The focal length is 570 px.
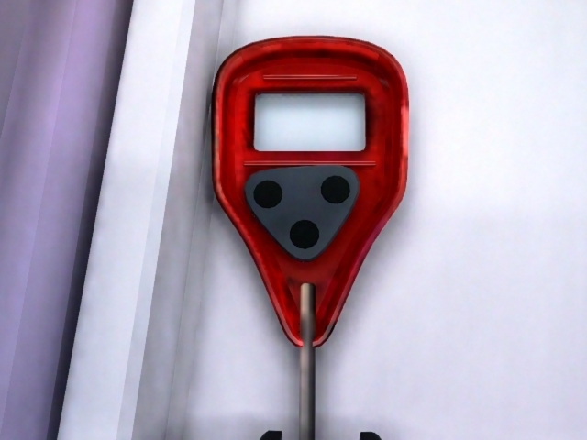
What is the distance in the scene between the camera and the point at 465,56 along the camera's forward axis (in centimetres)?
13.8

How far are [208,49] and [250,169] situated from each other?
1.13 inches

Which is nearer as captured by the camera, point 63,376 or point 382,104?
point 63,376

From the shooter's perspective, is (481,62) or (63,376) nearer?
(63,376)

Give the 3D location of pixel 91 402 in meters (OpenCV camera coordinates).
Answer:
(-0.034, 0.031, 0.097)

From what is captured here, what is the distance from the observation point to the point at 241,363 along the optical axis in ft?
0.404

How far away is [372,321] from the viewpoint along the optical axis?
0.408 ft

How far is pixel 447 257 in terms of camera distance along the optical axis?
0.127m

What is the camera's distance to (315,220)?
125mm

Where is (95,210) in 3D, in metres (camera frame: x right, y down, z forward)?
(-0.041, -0.002, 0.118)

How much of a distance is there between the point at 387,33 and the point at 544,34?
0.038 m

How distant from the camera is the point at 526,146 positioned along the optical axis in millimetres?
133

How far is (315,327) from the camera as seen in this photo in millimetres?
118

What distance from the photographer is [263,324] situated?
0.125m

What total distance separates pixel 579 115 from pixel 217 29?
0.087m

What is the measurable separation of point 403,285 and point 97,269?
0.064m
